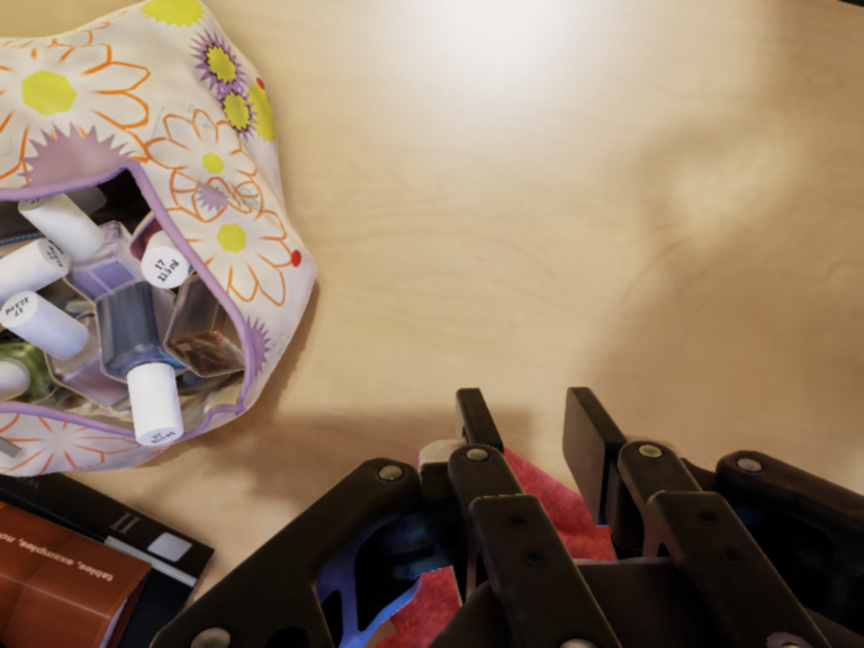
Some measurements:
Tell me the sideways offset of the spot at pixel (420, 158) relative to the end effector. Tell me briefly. Best guess: 2.6 cm to the left.
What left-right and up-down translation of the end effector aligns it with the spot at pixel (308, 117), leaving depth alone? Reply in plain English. 8.1 cm to the left and 9.0 cm up, then it's aligned.
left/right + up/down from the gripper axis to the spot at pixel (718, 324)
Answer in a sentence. In gripper coordinates, pointing the fingers straight at the spot at pixel (718, 324) calls for a shift of 13.3 cm to the right and 1.5 cm down.
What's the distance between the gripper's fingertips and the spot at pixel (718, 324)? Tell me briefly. Roughly 19.6 cm.
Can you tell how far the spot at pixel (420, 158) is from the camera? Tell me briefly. Approximately 30.1 cm.
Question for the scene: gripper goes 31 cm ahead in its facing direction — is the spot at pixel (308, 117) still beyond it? nope
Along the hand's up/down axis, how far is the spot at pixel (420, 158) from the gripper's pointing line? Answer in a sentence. That's 7.1 cm up, gripper frame.
